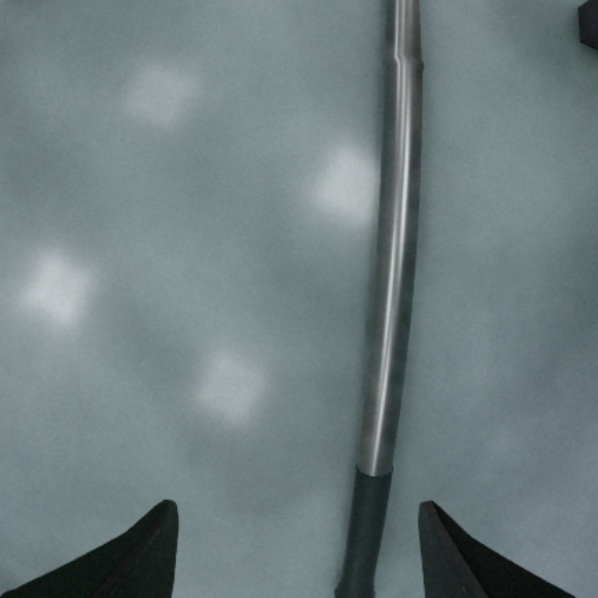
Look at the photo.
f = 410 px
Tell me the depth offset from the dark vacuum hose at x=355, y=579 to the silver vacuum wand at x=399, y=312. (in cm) Looks like -5.2 centimetres.
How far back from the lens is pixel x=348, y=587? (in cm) It's 36.0 centimetres away.
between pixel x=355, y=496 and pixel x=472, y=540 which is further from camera Pixel x=355, y=496 sits farther back.
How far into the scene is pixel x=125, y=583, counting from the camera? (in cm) 8.9 centimetres, roughly.
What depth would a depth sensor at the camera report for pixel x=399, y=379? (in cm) Approximately 31.5 centimetres.
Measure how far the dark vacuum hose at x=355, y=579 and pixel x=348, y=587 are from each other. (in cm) It's about 1.9 centimetres.
